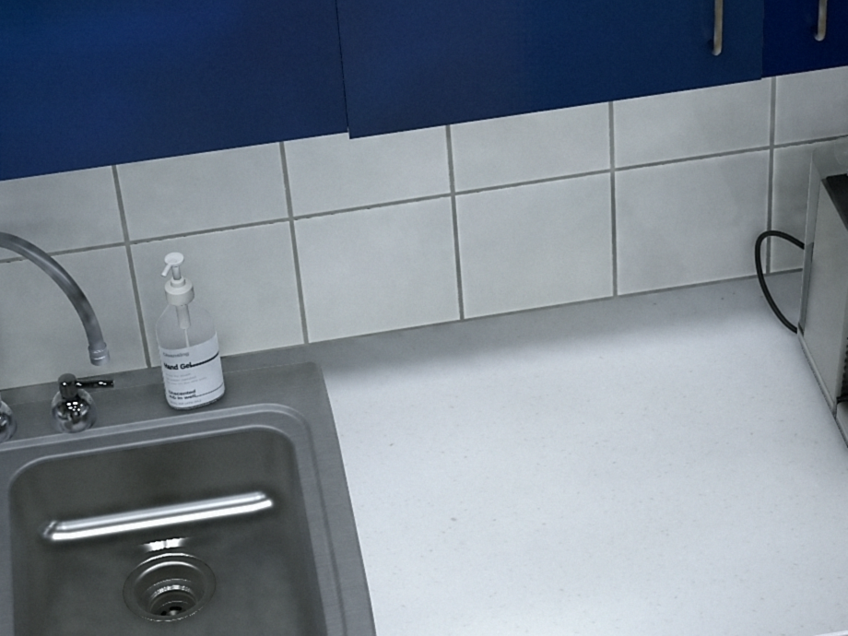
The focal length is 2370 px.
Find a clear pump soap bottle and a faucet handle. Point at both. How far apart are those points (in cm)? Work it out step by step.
Clear pump soap bottle: pixel (188, 387), depth ≈ 292.2 cm
Faucet handle: pixel (70, 387), depth ≈ 290.5 cm
Offset in the image plane ≈ 14.3 cm
Depth offset = 292.2 − 290.5 = 1.7 cm
Straight-line distance = √(offset in the image plane² + depth offset²) = √(14.3² + 1.7²) = 14.4 cm
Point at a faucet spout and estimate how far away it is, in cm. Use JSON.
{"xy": [62, 279], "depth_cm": 267.7}
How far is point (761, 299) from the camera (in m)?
3.04
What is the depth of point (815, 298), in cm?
283.8
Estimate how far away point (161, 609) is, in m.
2.94
